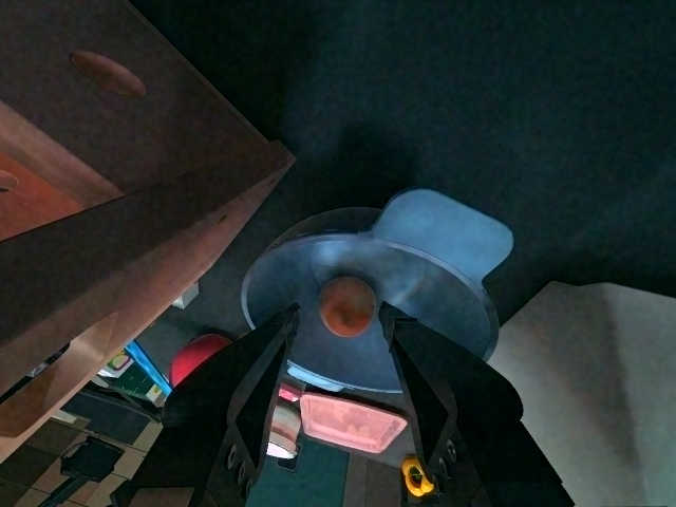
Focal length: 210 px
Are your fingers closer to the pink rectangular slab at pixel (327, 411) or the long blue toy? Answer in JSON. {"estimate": "long blue toy"}
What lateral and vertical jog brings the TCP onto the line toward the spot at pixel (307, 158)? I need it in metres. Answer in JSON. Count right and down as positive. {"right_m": -0.017, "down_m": -0.087}
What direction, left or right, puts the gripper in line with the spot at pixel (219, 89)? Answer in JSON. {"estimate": "left"}
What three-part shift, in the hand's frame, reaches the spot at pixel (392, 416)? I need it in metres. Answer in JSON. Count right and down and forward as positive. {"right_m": 0.068, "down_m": 0.216, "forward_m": 0.033}
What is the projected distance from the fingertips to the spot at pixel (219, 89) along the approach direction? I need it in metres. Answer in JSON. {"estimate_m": 0.018}
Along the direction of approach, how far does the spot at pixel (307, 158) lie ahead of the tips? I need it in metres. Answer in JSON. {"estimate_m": 0.015}
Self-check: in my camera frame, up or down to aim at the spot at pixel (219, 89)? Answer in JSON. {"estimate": "up"}
